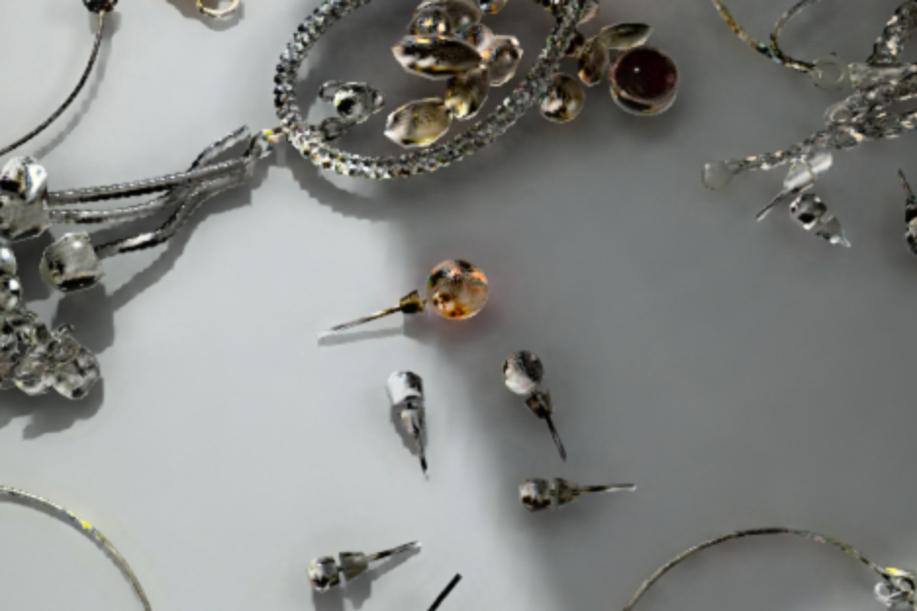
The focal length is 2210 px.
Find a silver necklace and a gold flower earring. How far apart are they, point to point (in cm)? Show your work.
Silver necklace: at (882, 65), depth ≈ 33.2 cm
Gold flower earring: at (463, 73), depth ≈ 33.1 cm
Offset in the image plane ≈ 6.3 cm
Depth offset = 33.2 − 33.1 = 0.1 cm
Distance = √(offset in the image plane² + depth offset²) = √(6.3² + 0.1²) = 6.3 cm
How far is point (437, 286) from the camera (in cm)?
31.3
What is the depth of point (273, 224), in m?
0.327
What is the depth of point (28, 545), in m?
0.305
